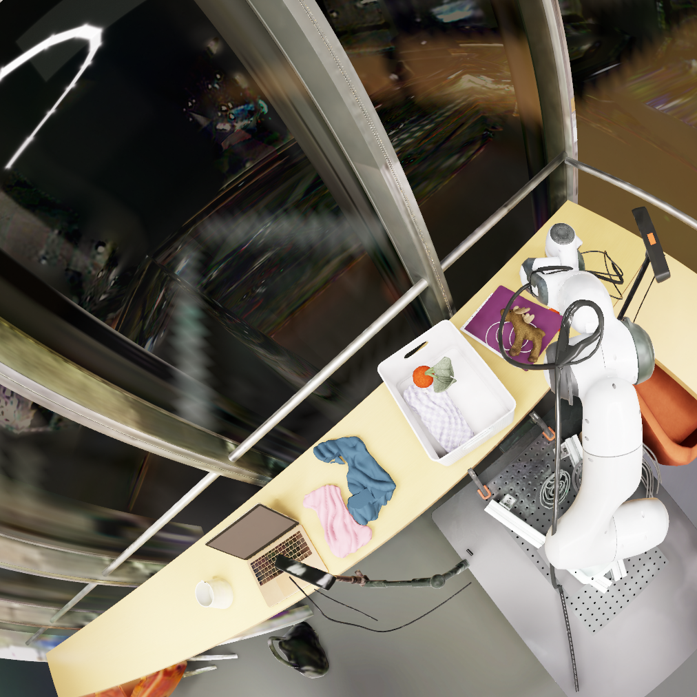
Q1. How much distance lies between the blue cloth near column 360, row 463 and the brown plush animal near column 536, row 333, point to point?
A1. Between the blue cloth near column 360, row 463 and the brown plush animal near column 536, row 333, the distance is 73.6 cm.

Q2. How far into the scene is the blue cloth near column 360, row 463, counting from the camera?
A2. The camera sees the blue cloth near column 360, row 463 at a depth of 114.0 cm.

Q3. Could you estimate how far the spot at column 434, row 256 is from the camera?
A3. As far as I can tell, the spot at column 434, row 256 is 110.1 cm from the camera.

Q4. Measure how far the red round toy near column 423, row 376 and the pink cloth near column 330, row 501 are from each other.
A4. Straight-line distance, the red round toy near column 423, row 376 to the pink cloth near column 330, row 501: 52.4 cm.

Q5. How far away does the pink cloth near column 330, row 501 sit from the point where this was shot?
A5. From the lens, the pink cloth near column 330, row 501 is about 110.8 cm away.

